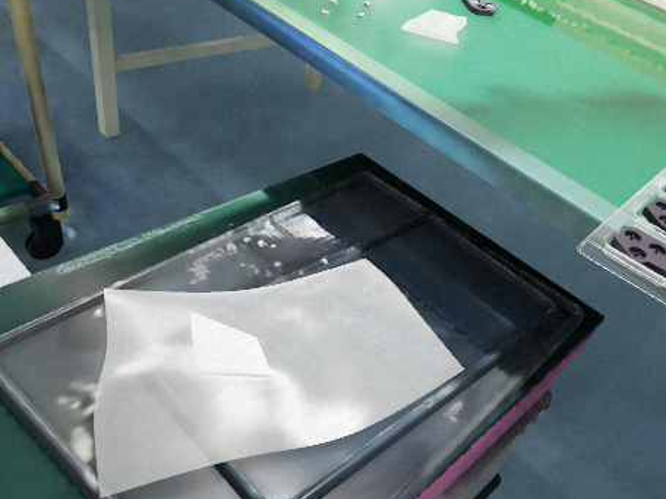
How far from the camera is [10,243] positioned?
1467 mm

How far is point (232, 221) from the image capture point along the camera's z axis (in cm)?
68.1

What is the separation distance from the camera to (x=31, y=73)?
120.0 cm

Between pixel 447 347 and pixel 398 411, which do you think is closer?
pixel 398 411

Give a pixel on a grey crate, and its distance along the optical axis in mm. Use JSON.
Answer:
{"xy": [482, 470], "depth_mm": 643}

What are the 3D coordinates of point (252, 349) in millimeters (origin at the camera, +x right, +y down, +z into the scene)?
(-62, 79, 505)

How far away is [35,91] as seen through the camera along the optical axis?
122.0 centimetres

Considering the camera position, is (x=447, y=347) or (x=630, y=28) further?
(x=630, y=28)

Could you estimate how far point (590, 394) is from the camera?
4.508 ft

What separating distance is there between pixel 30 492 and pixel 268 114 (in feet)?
5.864

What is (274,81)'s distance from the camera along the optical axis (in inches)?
90.73

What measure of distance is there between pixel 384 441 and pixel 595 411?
103.0cm

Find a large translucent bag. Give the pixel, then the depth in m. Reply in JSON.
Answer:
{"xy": [365, 347], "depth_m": 0.535}

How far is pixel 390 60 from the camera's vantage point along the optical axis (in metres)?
0.644

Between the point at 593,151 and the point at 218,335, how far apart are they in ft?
1.188

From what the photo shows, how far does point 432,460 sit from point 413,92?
1.068 ft

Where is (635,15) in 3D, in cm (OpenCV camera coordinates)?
(44.1, -33.8, 93.9)

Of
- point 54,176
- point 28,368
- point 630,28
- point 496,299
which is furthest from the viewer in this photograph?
point 54,176

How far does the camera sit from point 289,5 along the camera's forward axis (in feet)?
2.330
